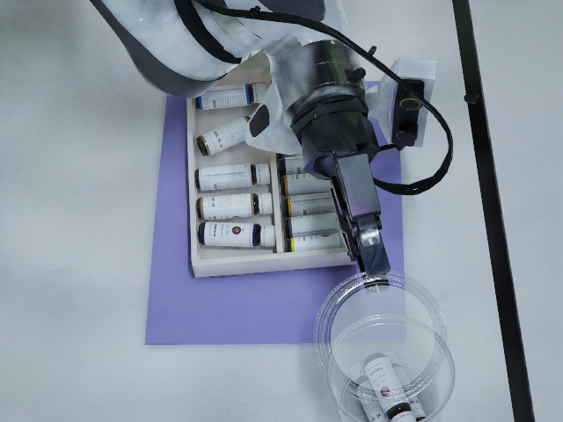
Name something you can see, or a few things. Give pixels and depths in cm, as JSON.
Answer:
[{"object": "white bottle", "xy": [226, 180], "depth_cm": 128.9}, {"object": "clear disc", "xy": [402, 329], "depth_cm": 109.8}]

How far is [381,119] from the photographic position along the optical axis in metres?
1.186

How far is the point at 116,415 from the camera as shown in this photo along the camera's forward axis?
3.858 feet

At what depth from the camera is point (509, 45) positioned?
54.91 inches

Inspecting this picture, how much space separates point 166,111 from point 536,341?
1.578 feet

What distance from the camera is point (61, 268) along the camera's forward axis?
50.02 inches

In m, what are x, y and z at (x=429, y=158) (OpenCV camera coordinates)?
(0.160, -0.056, 1.316)

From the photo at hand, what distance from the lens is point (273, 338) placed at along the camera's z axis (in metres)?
1.207

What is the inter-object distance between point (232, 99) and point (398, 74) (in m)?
0.288

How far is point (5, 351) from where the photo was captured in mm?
1222

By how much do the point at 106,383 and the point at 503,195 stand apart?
1.489 feet

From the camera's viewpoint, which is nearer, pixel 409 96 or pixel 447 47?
pixel 409 96

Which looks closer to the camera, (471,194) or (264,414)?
(264,414)

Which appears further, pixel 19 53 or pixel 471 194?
pixel 19 53

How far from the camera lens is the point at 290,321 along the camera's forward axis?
1.216 meters

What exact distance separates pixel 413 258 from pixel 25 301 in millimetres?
399

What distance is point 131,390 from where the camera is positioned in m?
1.189

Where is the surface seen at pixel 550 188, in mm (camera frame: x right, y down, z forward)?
(282, -24, 1285)
